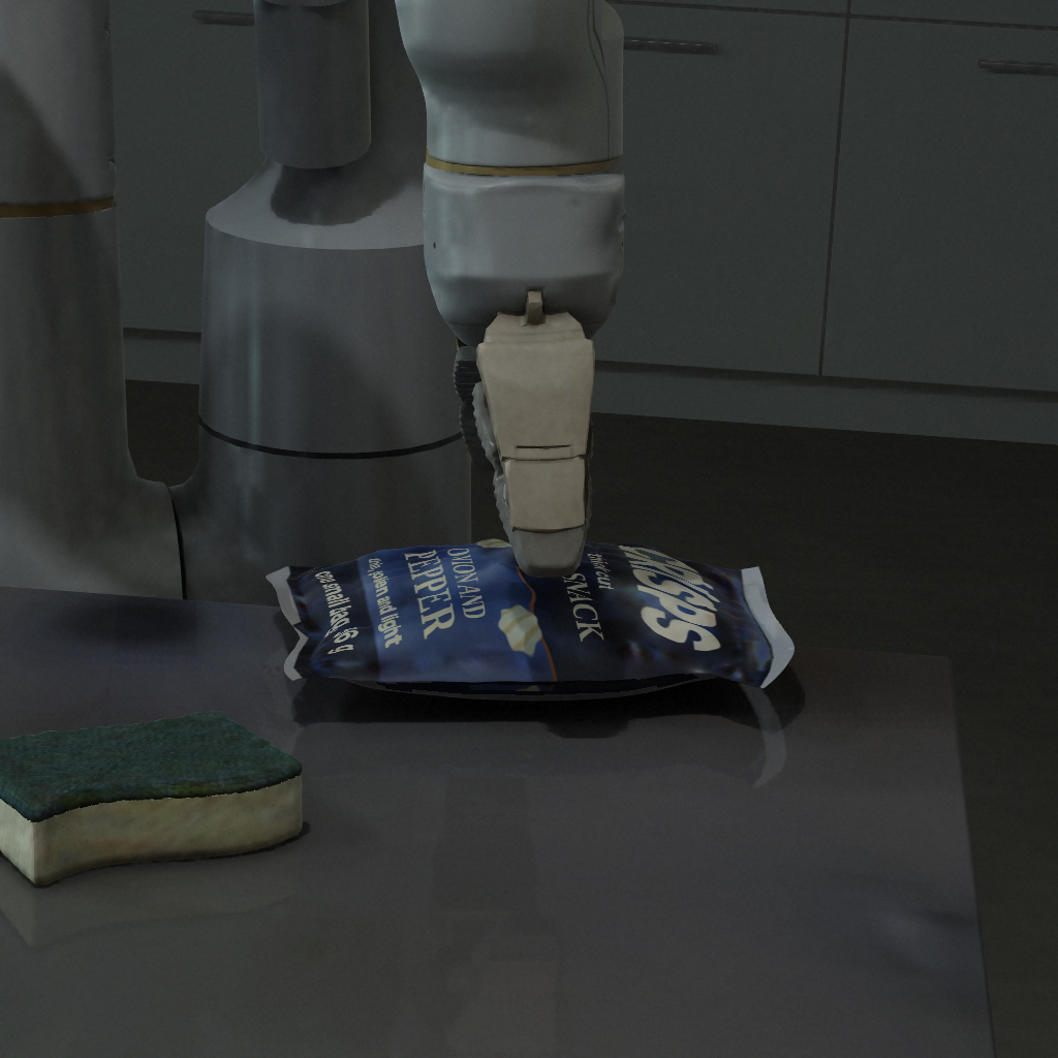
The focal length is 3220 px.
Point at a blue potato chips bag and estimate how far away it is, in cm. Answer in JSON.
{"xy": [383, 635], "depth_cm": 129.3}
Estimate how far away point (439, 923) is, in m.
1.097
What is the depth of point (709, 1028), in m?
1.030
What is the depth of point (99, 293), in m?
1.580
